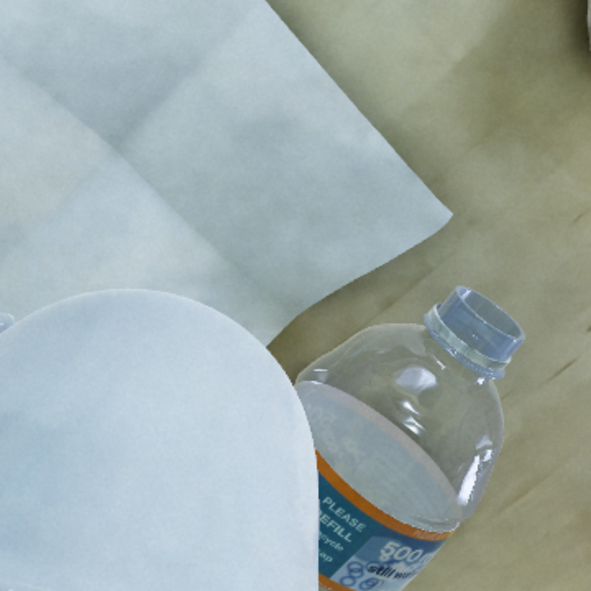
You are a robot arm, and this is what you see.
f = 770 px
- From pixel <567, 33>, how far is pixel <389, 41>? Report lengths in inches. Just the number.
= 2.1
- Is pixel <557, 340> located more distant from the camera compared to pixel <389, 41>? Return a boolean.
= True
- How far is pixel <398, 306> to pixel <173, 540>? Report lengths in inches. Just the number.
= 7.0
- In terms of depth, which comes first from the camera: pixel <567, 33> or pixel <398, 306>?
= pixel <567, 33>
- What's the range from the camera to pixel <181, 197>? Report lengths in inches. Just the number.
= 9.6
